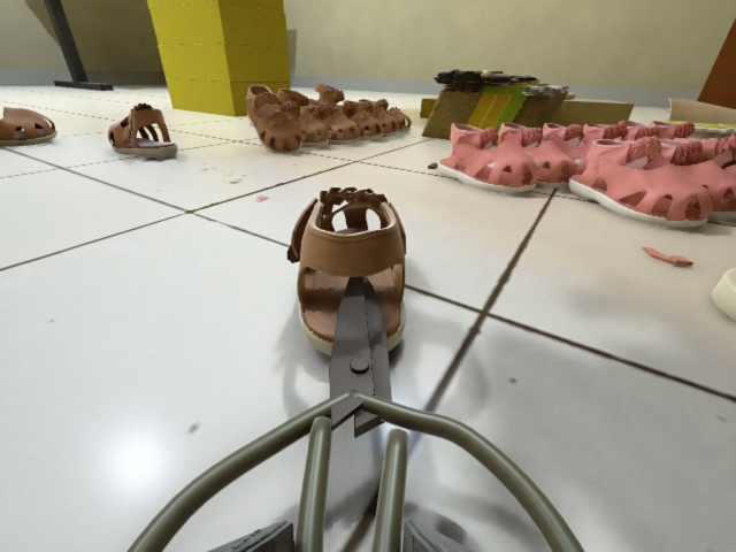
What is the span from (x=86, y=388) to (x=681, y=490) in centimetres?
24.5

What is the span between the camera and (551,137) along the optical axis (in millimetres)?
502

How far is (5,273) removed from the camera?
9.32 inches

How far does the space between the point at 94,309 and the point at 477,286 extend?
0.802 ft

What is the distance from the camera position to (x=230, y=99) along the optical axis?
104.6cm

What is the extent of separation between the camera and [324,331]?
164 millimetres

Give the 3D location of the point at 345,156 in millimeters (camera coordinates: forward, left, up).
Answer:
(597, 40, 210)

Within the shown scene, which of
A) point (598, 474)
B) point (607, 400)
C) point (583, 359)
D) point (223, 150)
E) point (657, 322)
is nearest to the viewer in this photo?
point (598, 474)

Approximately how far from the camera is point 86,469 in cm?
12.3

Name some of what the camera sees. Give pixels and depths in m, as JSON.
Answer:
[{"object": "brown sandal", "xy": [363, 247], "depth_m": 0.145}, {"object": "pink sandal", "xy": [615, 181], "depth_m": 0.375}, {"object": "scissors", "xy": [352, 391], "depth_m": 0.121}]

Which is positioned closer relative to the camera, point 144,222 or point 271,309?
point 271,309

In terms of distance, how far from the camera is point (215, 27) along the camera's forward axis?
96.0 centimetres

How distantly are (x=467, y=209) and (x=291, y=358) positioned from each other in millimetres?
276

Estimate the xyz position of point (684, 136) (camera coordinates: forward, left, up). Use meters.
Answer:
(0.558, -0.523, 0.231)

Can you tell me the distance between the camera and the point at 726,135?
2.388ft

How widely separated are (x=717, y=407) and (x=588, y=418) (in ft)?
0.207

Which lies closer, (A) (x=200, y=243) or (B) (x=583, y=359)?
(B) (x=583, y=359)

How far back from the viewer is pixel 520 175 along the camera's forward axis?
1.359 ft
